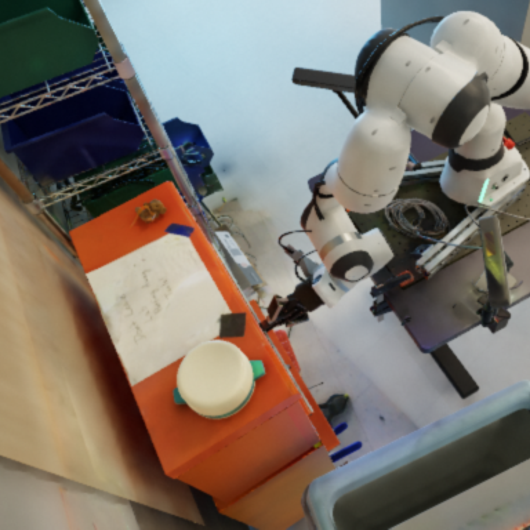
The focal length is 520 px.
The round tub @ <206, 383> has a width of 130 mm.
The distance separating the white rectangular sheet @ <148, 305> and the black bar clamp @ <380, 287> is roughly 509 mm.
